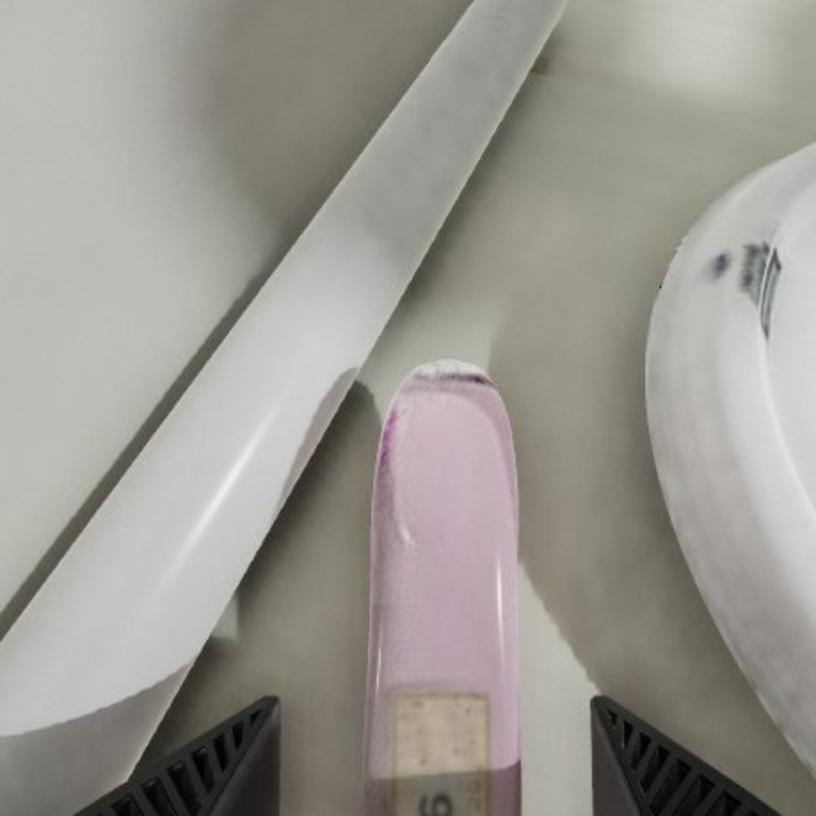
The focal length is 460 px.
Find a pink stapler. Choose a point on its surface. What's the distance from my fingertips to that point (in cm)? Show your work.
Where the fingertips would meet: at (437, 749), depth ≈ 8.9 cm
Pink stapler: at (452, 621), depth ≈ 7.5 cm
Forward = object depth − fingertip depth = 7.5 − 8.9 = -1.4 cm
Right of the fingertips ≈ 0.3 cm
Down from the fingertips ≈ -3.3 cm
Distance = √(forward² + right² + down²) = √((-1.4)² + 0.3² + (-3.3)²) = 3.6 cm
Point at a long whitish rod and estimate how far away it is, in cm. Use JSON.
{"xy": [79, 649], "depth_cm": 8.4}
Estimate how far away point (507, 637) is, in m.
0.075
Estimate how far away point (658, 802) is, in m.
0.065
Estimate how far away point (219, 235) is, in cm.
13.4
